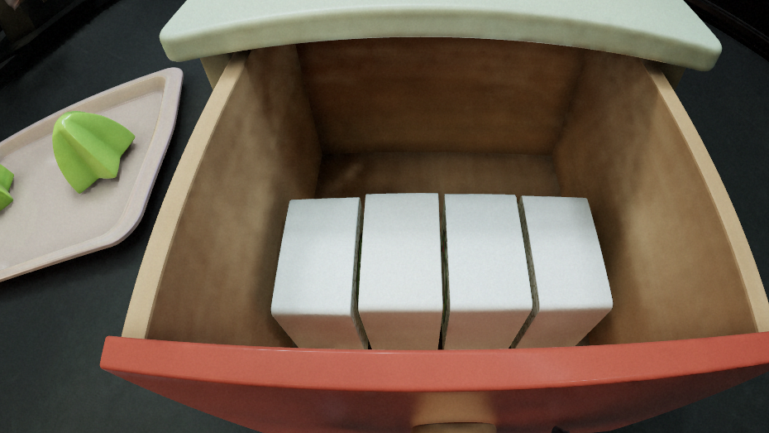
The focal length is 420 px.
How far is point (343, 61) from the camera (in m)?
0.136
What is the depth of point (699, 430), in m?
0.134
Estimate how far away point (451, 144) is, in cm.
17.5
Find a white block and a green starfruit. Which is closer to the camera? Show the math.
White block: at (403, 308), depth ~ 10.3 cm
Green starfruit: at (77, 146), depth ~ 16.6 cm
Compare the depths: 10.3 < 16.6
Closer: white block
